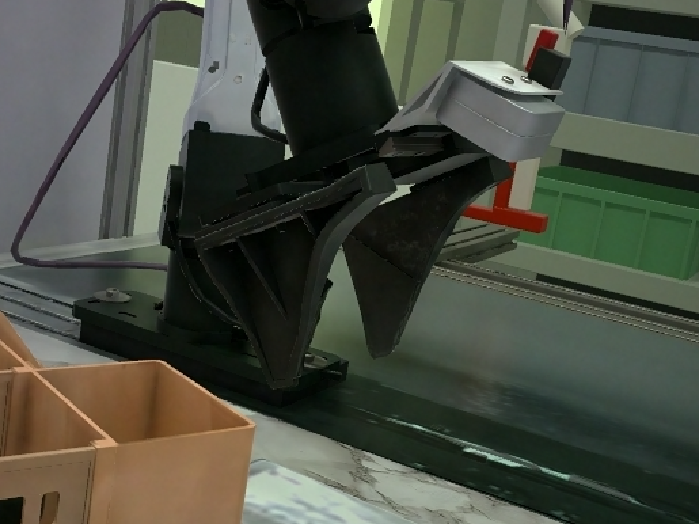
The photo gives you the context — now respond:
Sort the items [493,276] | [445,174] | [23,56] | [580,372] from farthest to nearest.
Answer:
[493,276], [23,56], [580,372], [445,174]

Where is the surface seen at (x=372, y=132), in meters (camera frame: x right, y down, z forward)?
(0.010, -0.058, 0.459)

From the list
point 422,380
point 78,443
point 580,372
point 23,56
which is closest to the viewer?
point 78,443

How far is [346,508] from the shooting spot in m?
0.546

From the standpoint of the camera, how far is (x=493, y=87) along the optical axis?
0.434 meters

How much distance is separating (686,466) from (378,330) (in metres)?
0.278

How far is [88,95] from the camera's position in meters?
1.049

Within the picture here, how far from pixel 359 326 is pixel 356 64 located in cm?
46.4

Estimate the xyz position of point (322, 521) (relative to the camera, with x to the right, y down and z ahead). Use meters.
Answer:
(-0.014, 0.133, 0.526)

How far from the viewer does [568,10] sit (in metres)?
0.446

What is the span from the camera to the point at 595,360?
0.940 metres

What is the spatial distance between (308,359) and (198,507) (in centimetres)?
30.6

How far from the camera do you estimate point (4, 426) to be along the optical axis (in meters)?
0.431

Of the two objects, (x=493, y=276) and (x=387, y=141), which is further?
(x=493, y=276)

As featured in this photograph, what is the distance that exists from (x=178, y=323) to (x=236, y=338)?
0.042m

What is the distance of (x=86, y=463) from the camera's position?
14.42 inches

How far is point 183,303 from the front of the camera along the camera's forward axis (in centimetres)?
71.6

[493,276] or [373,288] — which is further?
[493,276]

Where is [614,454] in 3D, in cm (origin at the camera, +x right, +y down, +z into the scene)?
(18.2, 13.2, 70.9)

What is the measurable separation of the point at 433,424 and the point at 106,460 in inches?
14.58

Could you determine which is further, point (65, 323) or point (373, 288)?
point (65, 323)

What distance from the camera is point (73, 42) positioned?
1012 mm

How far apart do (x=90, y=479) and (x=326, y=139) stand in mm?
194
